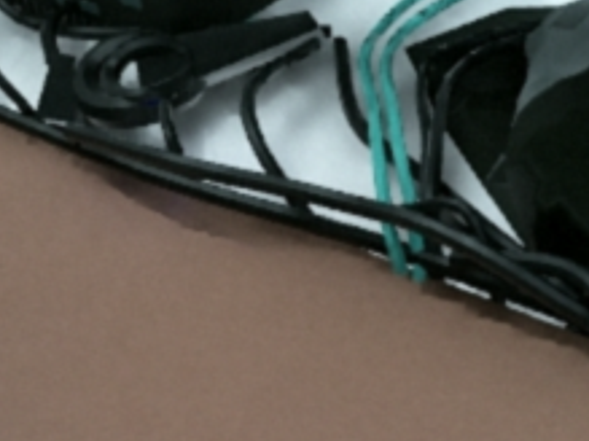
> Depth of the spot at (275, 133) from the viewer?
Roughly 726 mm
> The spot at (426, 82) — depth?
Roughly 728 mm
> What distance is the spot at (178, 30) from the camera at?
Roughly 770 mm
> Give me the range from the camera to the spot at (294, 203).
Roughly 652 mm
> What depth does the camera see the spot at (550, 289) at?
Roughly 573 mm
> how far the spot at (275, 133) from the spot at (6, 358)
Roughly 189 mm
